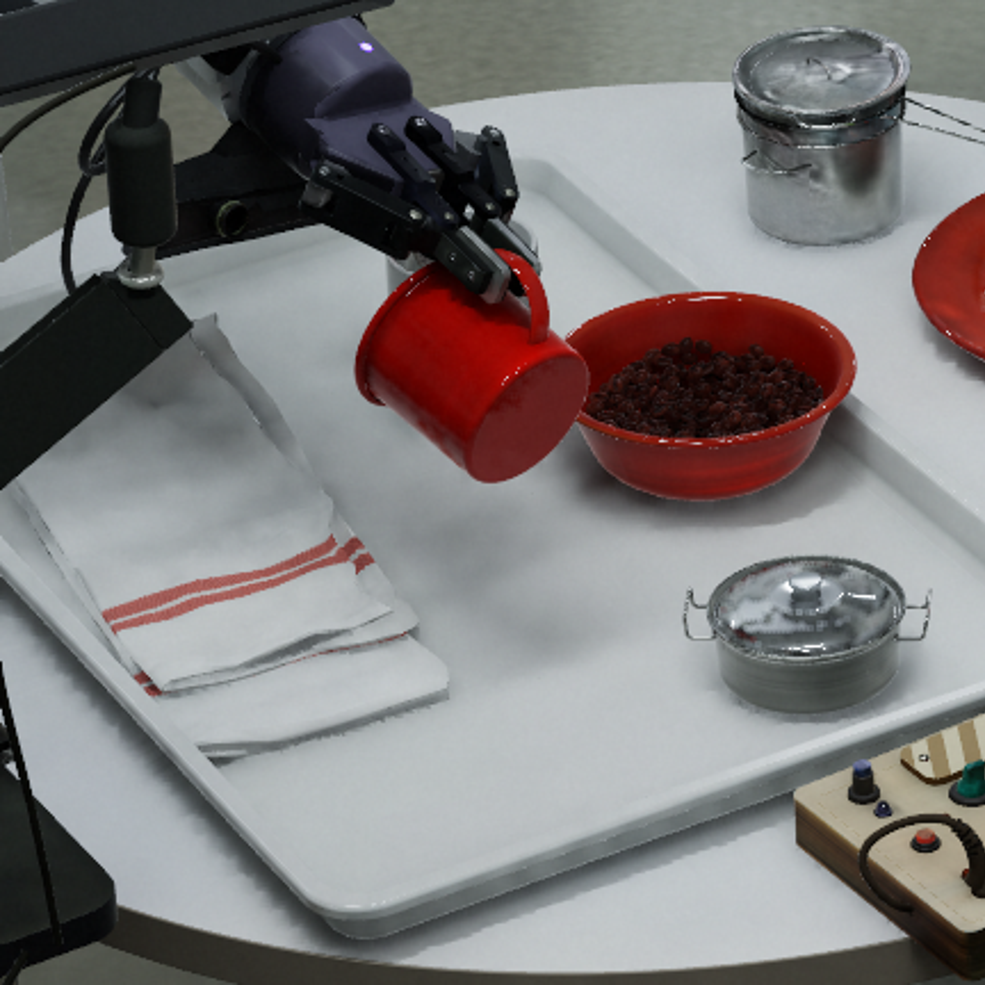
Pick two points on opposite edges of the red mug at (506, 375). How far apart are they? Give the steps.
Physical size ≈ 11.2 cm
Edges: (393, 292), (573, 424)
Size in pixels = √((573 − 393)² + (424 − 292)²) = 223 px
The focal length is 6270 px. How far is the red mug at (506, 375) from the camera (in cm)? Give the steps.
Depth = focal length × physical size ÷ size in pixels = 6270 × 11.2 ÷ 223 = 314.9 cm
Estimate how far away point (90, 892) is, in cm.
272.0
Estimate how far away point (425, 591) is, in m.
3.20
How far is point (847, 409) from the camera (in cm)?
329.4
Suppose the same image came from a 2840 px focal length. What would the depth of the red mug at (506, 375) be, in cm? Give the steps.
Depth = focal length × physical size ÷ size in pixels = 2840 × 11.2 ÷ 223 = 142.6 cm
